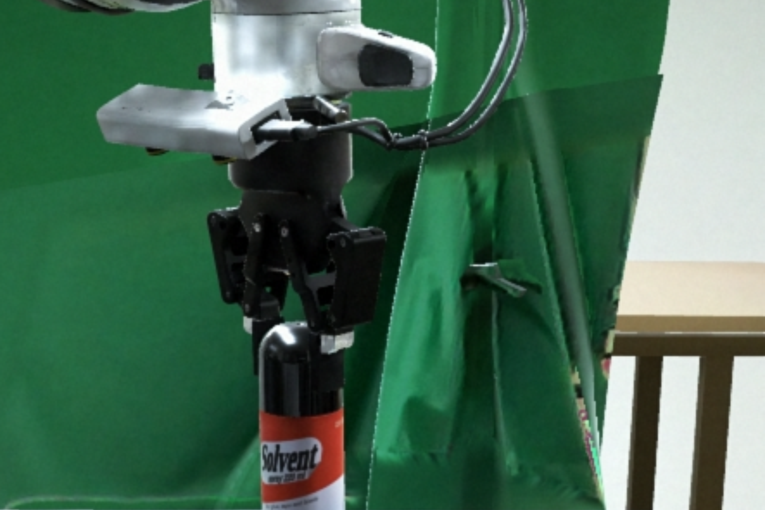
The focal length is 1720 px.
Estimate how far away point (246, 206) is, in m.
1.06
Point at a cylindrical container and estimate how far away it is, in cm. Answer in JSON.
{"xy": [315, 445], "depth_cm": 105.9}
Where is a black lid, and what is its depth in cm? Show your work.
Position in the image: (280, 362)
Edge pixels: (301, 321), (301, 416)
Span in pixels = 416 − 321 = 95 px
Physical span ≈ 5.8 cm
Depth = focal length × physical span ÷ span in pixels = 1720 × 5.8 ÷ 95 = 105.0 cm
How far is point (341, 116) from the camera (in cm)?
96.7
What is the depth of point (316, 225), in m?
1.01
